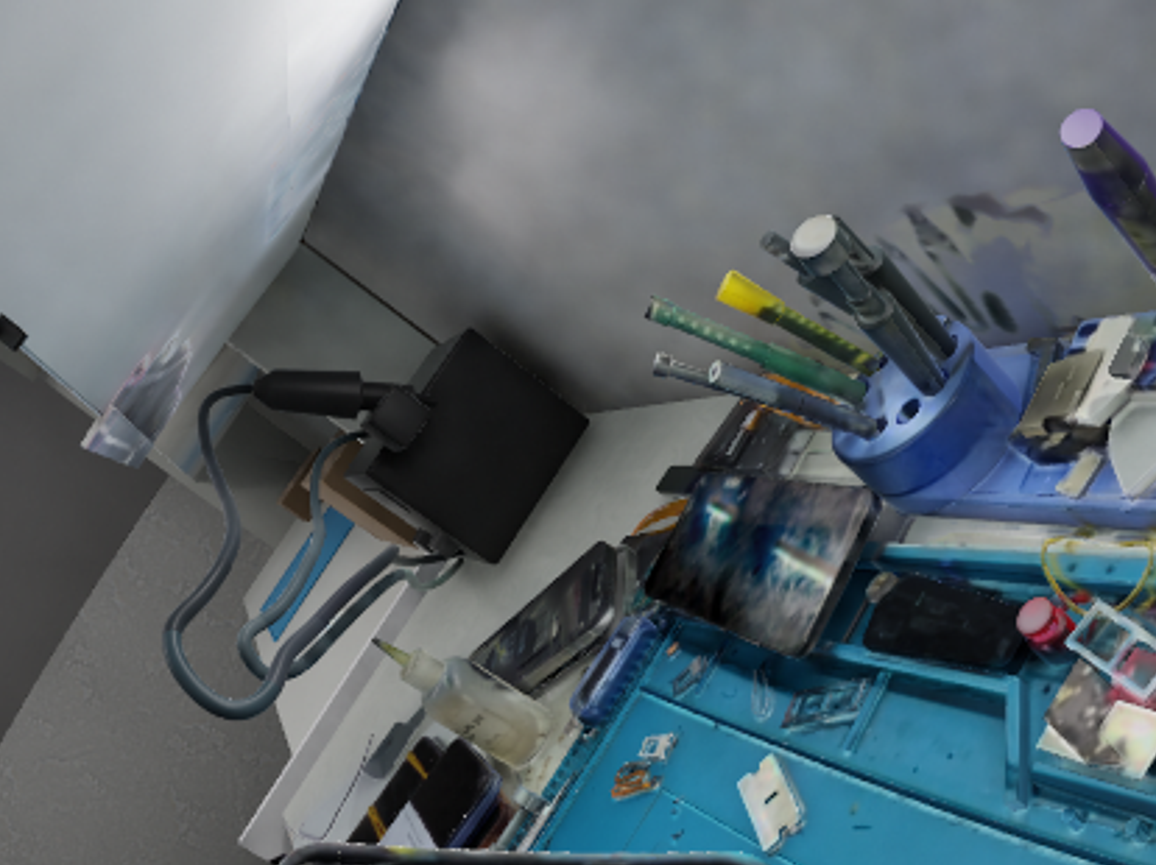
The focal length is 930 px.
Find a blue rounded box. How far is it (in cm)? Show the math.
Pixel: (632, 629)
Edges: (567, 736), (645, 619)
Apparent span = sqrt((645 - 567)^2 + (736 - 619)^2) = 141 px
True span: about 7.2 cm
Distance = focal length * true span / apparent span = 930 * 7.2 / 141 = 47.5 cm
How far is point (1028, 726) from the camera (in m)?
0.249
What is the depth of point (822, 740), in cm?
32.6
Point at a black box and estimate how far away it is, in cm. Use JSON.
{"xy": [462, 495], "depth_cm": 72.4}
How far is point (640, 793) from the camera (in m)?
0.401
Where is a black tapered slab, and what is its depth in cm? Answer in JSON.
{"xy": [956, 637], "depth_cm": 28.8}
